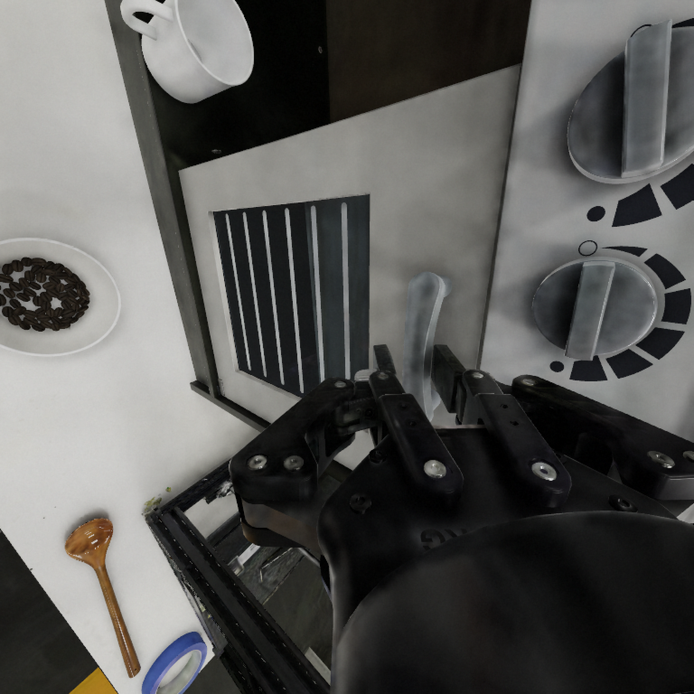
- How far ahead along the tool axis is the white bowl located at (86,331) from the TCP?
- 6.5 inches
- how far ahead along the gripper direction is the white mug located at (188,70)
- 7.3 inches
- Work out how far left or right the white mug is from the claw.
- 7.1 inches to the left
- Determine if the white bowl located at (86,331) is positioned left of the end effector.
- Yes
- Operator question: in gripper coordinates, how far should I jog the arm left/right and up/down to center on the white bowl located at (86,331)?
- 13.2 inches to the left; 1.6 inches down
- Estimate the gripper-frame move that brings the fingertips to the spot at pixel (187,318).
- 10.5 inches to the left; 2.1 inches down; 9.9 inches forward
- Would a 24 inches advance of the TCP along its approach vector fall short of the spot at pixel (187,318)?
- No
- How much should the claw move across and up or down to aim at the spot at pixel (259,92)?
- 5.9 inches to the left; 9.0 inches up
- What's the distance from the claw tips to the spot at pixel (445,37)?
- 16.8 inches
